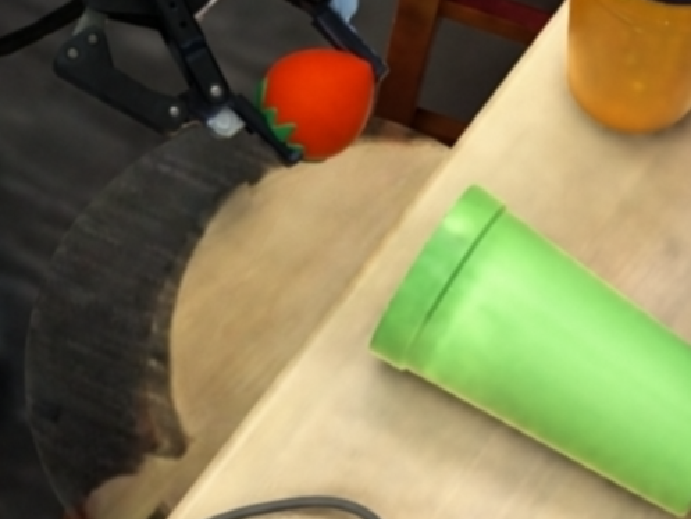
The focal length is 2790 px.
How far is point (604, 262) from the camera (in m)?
1.26
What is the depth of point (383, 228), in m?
1.47
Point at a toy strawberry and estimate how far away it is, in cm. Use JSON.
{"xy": [321, 106], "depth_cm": 114.0}
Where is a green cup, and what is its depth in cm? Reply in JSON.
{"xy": [637, 394], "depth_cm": 116.1}
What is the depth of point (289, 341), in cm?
143.8
